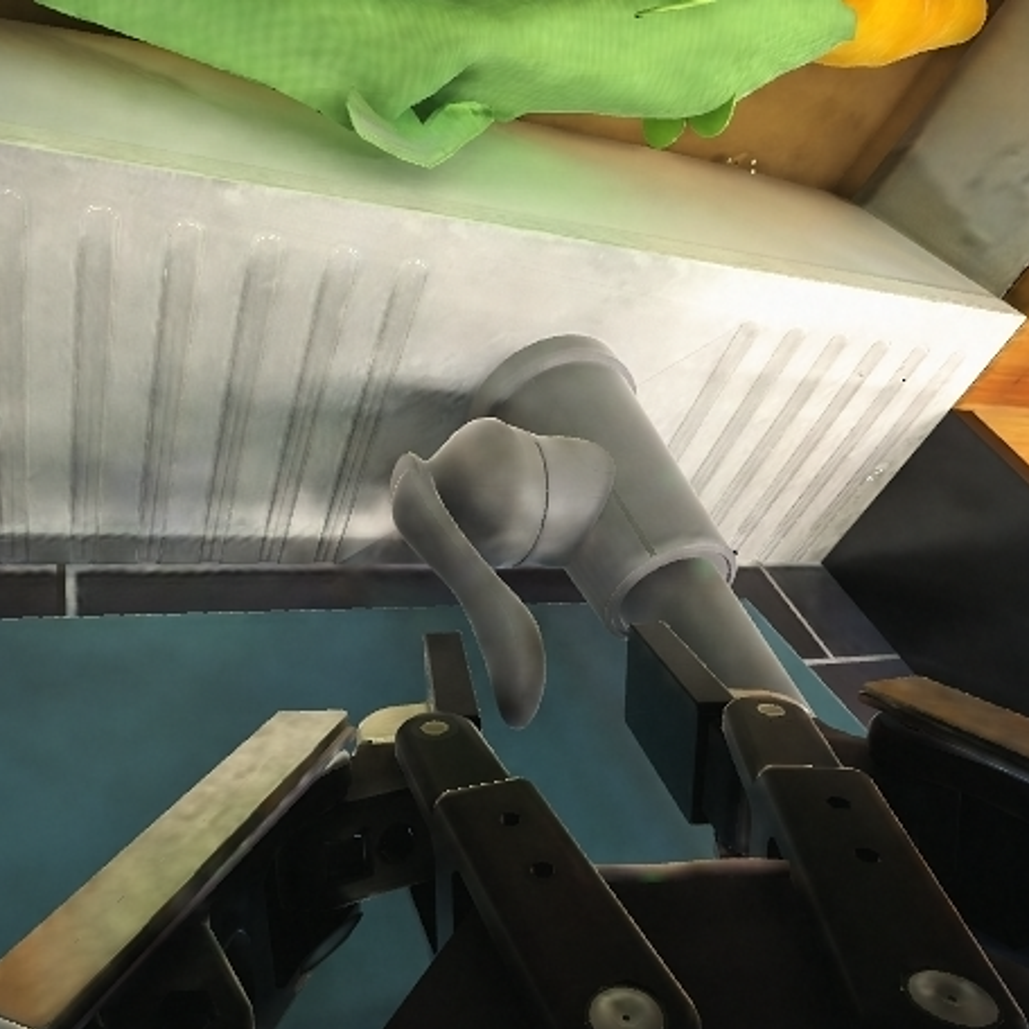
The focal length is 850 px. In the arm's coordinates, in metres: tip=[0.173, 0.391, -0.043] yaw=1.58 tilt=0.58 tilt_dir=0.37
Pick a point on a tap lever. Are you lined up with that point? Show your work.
Tap lever: pixel (481, 499)
Going straight down, the gripper lands at: (479, 536)
Offset right in the image ≈ 0.002 m
Offset up in the image ≈ 0.008 m
Image right, in the arm's axes = (cos(yaw), sin(yaw)) = (cos(1.58), sin(1.58)) = (-0.009, 1.000)
Image up, in the arm's axes = (-sin(yaw), cos(yaw)) = (-1.000, -0.009)
Move = offset right × image right + offset up × image up = 0.002 × (-0.009, 1.000) + 0.008 × (-1.000, -0.009) = (-0.008, 0.002) m
New position = tip + move = (0.173, 0.391) + (-0.008, 0.002) = (0.165, 0.393) m
Distance to move = √((-0.008)² + 0.002²) = 0.008 m
Lined up (within 0.02 m)? 0.008 < 0.02, so yes
